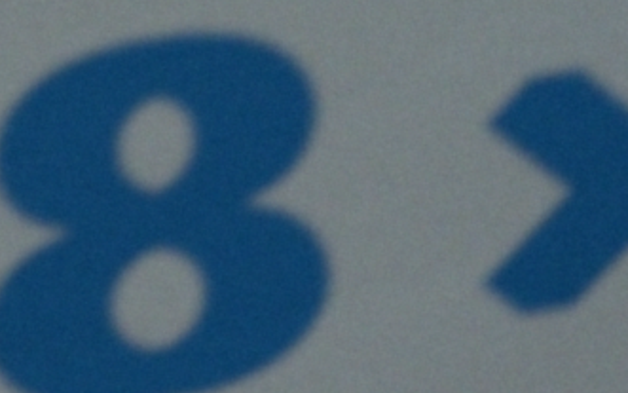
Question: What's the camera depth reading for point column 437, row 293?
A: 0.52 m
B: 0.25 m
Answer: A

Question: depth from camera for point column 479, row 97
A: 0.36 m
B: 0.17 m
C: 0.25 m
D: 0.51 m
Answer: D

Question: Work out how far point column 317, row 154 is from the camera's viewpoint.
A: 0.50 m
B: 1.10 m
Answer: A

